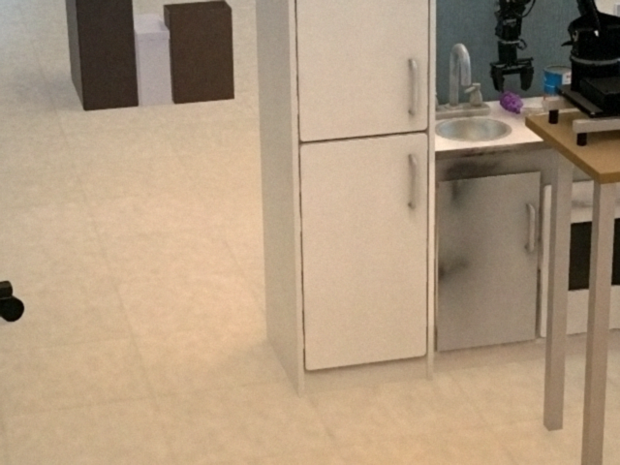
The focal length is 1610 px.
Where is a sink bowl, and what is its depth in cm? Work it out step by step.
Pixel: (489, 130)
Opposite edges: (473, 117), (473, 141)
Span in the image = 141 - 117 = 24 px
Real span ≈ 5.0 cm
Distance from the camera = focal length × real span / span in the image = 1610 × 5.0 / 24 = 335.4 cm
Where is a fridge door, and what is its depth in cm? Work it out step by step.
Pixel: (372, 270)
Opposite edges: (301, 252), (427, 249)
Span in the image = √((427 - 301)² + (252 - 249)²) = 126 px
Real span ≈ 26.2 cm
Distance from the camera = focal length × real span / span in the image = 1610 × 26.2 / 126 = 334.8 cm
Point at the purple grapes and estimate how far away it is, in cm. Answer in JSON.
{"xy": [515, 104], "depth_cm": 341.1}
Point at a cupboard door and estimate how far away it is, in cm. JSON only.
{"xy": [484, 245], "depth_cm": 329.0}
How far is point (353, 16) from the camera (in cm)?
304.6
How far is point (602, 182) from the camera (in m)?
2.760
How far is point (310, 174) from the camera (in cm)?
313.7
